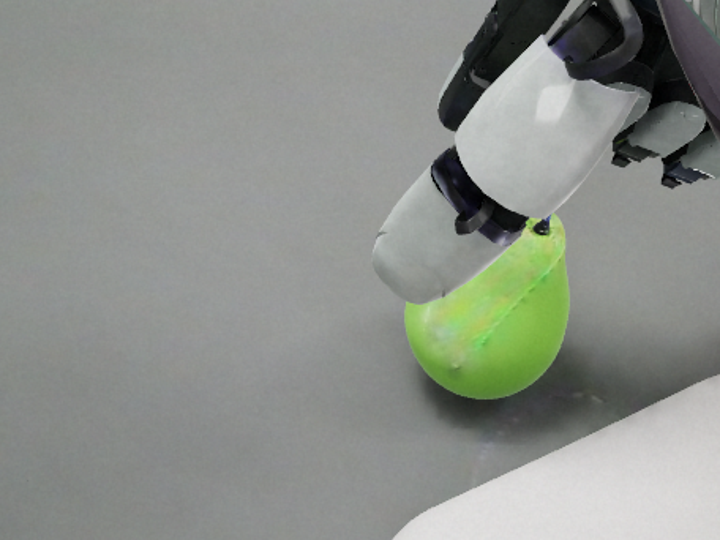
closer to camera (point (444, 335) vs point (638, 131)): Point (638, 131)
point (693, 117) vs point (550, 384) farther: Point (550, 384)
closer one (point (468, 89), point (109, 253)): Point (468, 89)
point (7, 427) → point (638, 131) length: 28.2 cm
point (7, 427) depth: 73.4 cm
